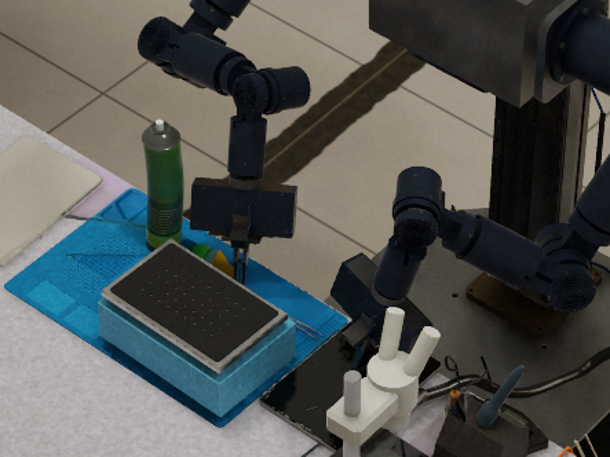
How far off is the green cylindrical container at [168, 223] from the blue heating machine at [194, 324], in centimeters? 27 cm.
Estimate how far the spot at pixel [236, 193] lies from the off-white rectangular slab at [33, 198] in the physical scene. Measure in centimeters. 40 cm.
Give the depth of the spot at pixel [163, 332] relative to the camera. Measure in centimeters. 433 cm.
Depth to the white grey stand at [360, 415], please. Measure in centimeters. 398 cm.
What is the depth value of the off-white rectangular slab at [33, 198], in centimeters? 469 cm.
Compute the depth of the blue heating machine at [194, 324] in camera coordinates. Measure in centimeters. 434 cm.
